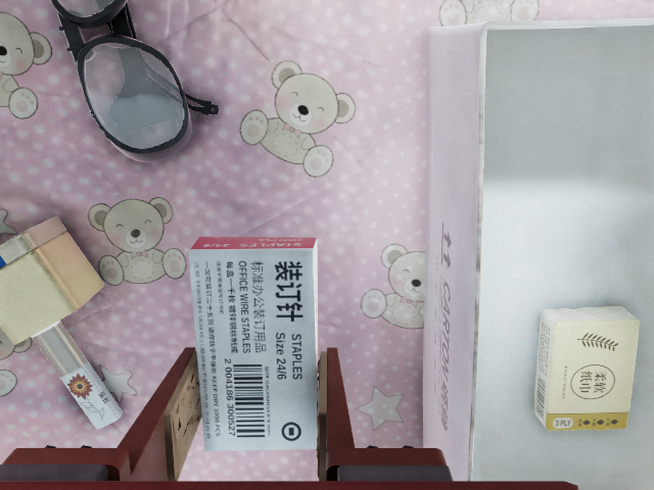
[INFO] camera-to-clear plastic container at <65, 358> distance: 0.374 metres
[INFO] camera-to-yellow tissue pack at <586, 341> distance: 0.354 metres
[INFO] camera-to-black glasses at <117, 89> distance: 0.320 metres
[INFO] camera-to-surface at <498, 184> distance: 0.355 metres
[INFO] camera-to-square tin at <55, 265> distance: 0.328 metres
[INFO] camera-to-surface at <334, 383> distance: 0.171 metres
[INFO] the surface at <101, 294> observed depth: 0.378 metres
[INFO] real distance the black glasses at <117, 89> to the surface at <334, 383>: 0.228 metres
